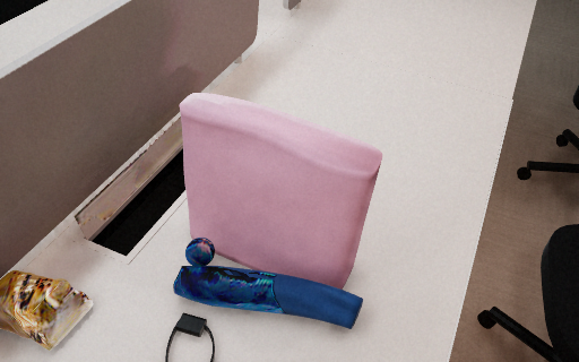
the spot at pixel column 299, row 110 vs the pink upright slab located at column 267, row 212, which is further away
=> The spot at pixel column 299, row 110
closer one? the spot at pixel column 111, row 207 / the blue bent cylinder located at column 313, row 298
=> The blue bent cylinder located at column 313, row 298
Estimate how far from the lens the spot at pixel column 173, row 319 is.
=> Roughly 86.3 centimeters
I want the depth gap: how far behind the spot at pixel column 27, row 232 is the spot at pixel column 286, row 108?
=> Roughly 42.2 centimeters
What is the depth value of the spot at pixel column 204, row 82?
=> Roughly 130.6 centimeters
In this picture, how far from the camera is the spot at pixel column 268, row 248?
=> Roughly 89.5 centimeters
